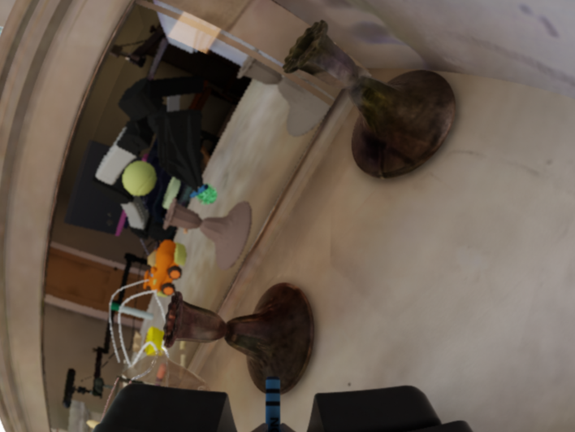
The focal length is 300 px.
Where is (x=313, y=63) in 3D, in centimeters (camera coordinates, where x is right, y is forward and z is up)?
(1.5, 15.4, 8.7)

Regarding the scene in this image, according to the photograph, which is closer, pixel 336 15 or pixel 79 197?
pixel 336 15

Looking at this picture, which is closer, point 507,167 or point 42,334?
point 507,167

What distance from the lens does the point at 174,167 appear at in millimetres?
234

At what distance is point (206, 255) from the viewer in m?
0.279

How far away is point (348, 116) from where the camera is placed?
26.0 cm

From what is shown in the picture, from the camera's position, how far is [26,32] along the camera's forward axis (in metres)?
0.118

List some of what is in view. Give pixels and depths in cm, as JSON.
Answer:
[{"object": "dark candlestick holder", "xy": [290, 341], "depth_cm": 19.8}]

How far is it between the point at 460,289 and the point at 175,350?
31.9 cm

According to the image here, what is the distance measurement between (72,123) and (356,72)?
0.207 m

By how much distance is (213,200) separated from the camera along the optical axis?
25.9 cm

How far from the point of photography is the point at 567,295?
7.9 cm

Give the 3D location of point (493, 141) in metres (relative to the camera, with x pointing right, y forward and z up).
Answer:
(0.113, 0.133, 0.044)

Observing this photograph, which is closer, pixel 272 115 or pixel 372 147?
pixel 372 147

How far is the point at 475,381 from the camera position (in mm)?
98

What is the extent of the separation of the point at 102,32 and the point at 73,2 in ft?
0.130

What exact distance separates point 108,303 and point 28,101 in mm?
211

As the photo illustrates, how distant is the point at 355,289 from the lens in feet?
0.599
